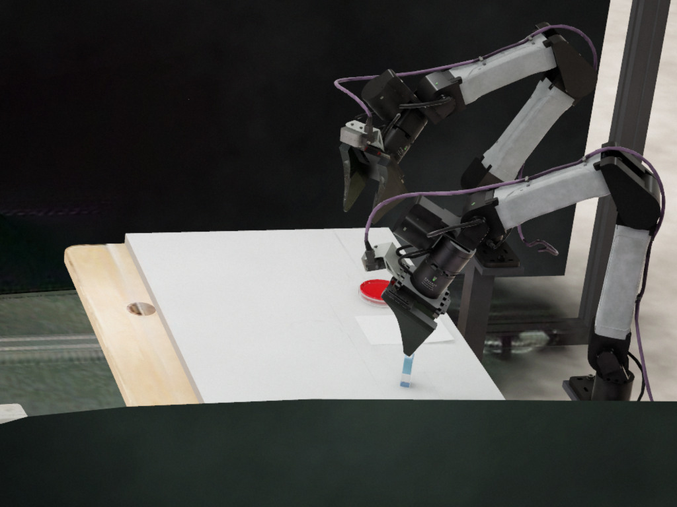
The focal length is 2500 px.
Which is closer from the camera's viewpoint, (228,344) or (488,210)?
(488,210)

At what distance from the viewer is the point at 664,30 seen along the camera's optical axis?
531.8 centimetres

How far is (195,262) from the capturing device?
4404mm

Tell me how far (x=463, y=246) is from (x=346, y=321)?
40.0cm

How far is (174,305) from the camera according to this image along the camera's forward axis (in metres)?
4.245

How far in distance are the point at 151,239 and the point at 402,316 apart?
0.674 meters

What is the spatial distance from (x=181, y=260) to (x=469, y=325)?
57.4cm

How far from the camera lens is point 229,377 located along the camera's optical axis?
4.035 meters

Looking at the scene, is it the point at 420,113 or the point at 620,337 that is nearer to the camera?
the point at 620,337

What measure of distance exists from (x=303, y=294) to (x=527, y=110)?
532mm

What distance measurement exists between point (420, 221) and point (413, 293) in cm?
12.2

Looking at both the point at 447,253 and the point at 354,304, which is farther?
the point at 354,304

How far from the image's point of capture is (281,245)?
4.507 metres

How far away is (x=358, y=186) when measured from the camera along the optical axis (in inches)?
173.89

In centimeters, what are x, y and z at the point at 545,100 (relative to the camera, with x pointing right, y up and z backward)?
(36.8, 27.3, -444.4)

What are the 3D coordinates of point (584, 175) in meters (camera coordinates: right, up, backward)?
(0.378, 0.120, -3.848)

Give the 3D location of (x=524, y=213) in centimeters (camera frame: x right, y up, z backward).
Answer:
(29.0, 6.2, -388.8)

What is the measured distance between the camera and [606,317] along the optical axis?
155.16 inches

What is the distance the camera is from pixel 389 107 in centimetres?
435.6

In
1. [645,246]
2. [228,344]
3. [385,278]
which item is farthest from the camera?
[385,278]

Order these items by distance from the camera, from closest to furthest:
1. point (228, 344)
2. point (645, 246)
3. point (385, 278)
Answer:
point (645, 246), point (228, 344), point (385, 278)

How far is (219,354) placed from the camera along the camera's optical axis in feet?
13.459

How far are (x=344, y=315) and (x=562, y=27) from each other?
0.654 m
